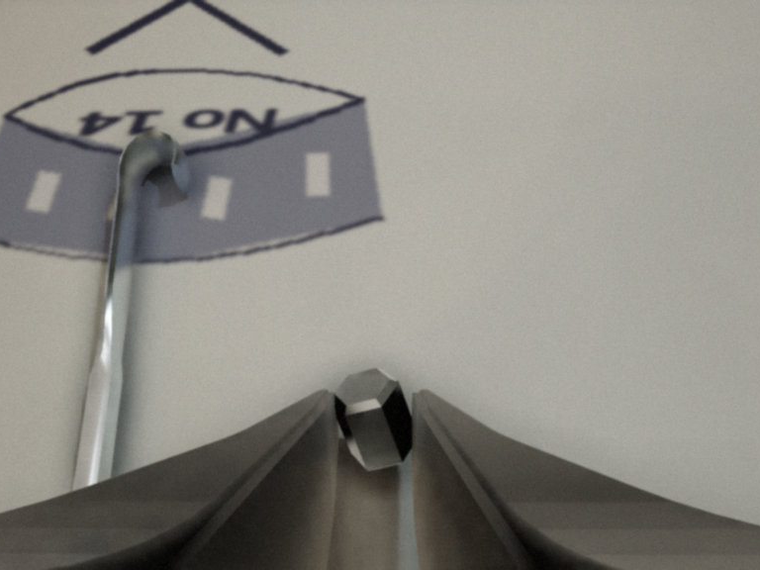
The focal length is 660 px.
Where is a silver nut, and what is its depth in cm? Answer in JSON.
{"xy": [370, 407], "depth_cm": 9.5}
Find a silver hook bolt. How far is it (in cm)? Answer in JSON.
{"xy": [120, 277], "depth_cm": 12.2}
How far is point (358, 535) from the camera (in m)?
0.108
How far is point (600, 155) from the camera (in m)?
0.151
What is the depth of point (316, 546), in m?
0.079
